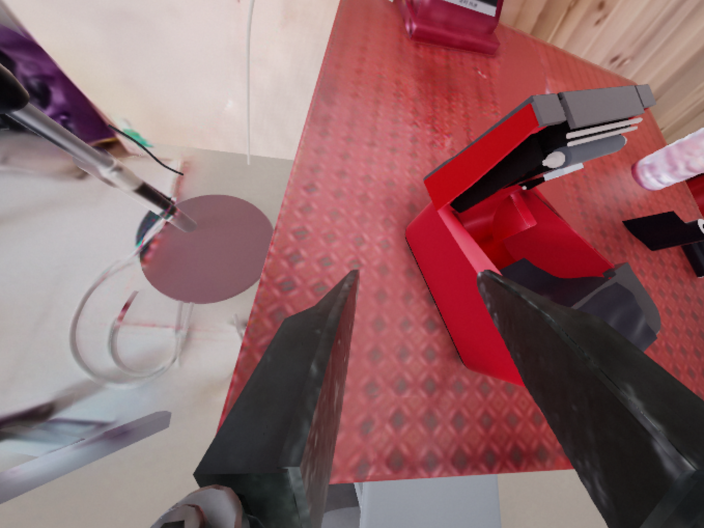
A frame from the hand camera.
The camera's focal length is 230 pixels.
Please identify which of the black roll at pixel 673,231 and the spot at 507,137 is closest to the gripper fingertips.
The spot at 507,137
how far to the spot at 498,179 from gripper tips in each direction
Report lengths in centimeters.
Right 5.6 centimetres, then up 2.7 centimetres, then forward 6.8 centimetres
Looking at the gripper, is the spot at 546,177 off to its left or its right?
Right
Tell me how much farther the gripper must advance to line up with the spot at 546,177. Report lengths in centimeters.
Approximately 7.5 centimetres
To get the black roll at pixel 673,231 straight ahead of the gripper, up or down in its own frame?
Down
